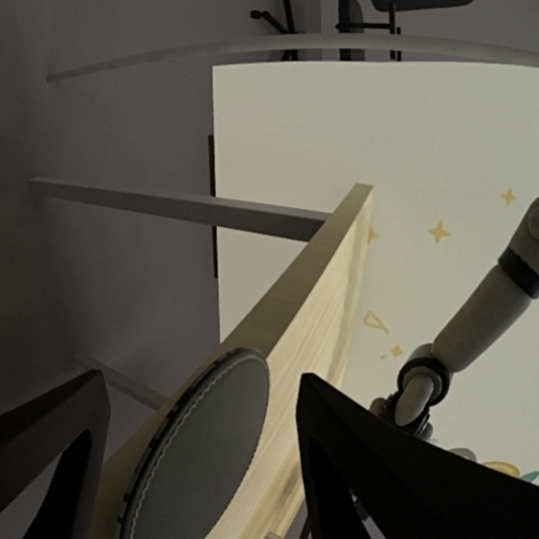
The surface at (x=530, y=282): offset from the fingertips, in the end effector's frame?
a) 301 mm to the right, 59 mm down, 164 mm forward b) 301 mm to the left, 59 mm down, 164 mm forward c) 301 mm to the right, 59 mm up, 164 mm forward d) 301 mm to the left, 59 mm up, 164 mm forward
a)
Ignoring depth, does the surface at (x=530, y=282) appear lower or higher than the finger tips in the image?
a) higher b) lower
a)
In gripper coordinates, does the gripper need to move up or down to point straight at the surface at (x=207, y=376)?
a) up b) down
b)
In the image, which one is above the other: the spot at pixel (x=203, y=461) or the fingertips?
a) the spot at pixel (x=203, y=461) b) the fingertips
b)
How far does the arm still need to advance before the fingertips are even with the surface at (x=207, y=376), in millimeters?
20 mm
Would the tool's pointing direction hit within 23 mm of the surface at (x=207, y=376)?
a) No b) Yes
b)
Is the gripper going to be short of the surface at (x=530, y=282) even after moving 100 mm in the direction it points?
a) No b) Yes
b)
